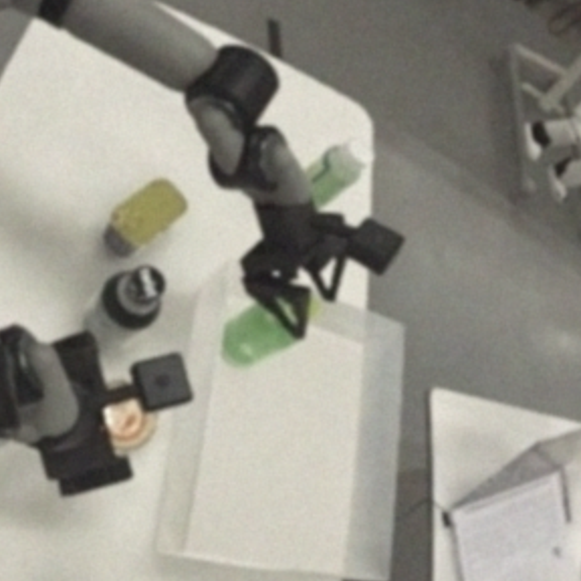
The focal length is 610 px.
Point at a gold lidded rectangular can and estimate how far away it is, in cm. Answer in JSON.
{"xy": [126, 237], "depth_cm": 67.6}
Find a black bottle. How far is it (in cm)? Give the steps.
Pixel: (107, 319)
Edge pixels: (96, 290), (141, 334)
Apparent span = sqrt((141 - 96)**2 + (334 - 290)**2) = 63 px
Physical span ~ 6.4 cm
Distance = focal length * physical span / apparent span = 610 * 6.4 / 63 = 62.0 cm
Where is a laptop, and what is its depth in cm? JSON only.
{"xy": [529, 539], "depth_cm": 106.7}
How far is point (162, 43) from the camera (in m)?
0.435
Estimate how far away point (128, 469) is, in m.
0.515
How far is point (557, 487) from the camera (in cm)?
115.3
